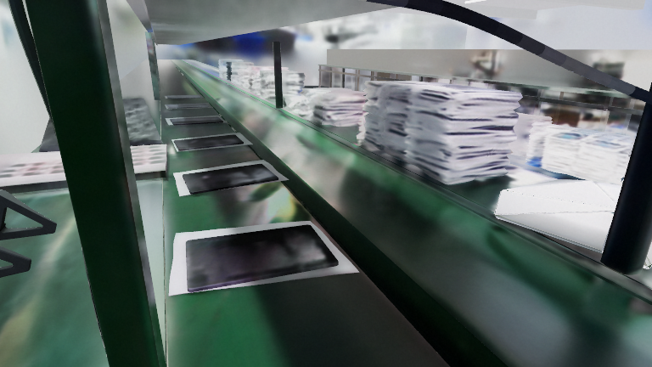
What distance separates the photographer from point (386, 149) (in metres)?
1.296

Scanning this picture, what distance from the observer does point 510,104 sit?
1.011 metres

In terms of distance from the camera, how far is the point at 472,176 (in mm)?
1053

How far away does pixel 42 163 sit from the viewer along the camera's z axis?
1.037 meters

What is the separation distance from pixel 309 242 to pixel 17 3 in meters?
0.526

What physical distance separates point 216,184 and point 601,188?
834mm

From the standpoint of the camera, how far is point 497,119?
102.6 centimetres

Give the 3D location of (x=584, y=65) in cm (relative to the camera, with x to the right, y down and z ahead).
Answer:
(28.8, -13.1, 42.4)

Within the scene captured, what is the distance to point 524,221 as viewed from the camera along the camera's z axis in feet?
2.473

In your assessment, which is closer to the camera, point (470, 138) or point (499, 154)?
point (470, 138)

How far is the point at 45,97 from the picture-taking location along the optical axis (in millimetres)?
253

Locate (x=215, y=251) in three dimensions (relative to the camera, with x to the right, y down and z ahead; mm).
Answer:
(-186, 115, 639)

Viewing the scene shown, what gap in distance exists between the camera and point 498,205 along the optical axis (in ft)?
2.659

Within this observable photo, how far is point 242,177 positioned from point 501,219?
2.065 ft

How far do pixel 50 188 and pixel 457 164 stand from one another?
3.301 ft

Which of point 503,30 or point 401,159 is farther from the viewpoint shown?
point 401,159

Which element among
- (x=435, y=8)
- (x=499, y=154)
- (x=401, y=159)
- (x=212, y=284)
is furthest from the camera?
(x=401, y=159)

